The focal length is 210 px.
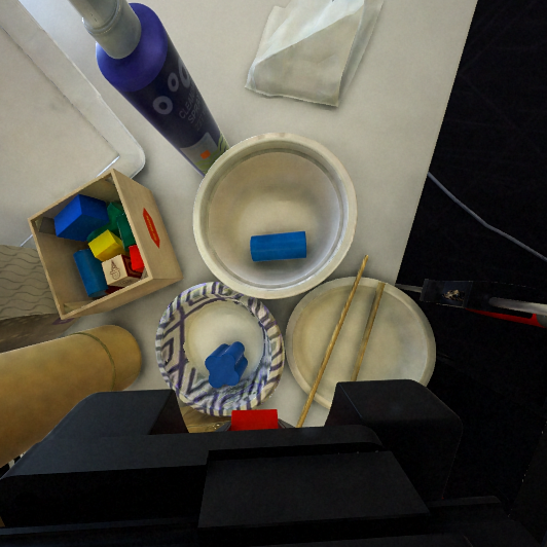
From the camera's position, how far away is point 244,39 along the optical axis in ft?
0.866

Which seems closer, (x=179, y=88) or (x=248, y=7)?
(x=179, y=88)

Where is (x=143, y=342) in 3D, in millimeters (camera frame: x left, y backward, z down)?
(186, -268, 99)

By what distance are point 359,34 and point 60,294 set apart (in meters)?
0.452

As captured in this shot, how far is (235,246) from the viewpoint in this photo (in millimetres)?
250

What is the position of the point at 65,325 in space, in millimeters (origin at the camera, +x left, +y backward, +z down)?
(305, -267, 76)

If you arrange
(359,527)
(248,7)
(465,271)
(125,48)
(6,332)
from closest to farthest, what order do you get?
(359,527)
(125,48)
(6,332)
(248,7)
(465,271)

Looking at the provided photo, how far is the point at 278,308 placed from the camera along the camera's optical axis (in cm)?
25.3

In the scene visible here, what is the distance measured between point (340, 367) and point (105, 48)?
1.062 ft

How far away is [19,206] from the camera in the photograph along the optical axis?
244 millimetres

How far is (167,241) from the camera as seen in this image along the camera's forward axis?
0.259m

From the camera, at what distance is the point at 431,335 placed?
8.74 inches

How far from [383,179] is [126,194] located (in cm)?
28.3

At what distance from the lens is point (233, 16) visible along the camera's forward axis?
266 millimetres

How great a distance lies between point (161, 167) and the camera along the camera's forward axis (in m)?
0.271

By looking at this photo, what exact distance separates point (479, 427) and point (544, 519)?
15.4 centimetres

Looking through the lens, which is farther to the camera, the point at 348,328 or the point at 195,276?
the point at 195,276
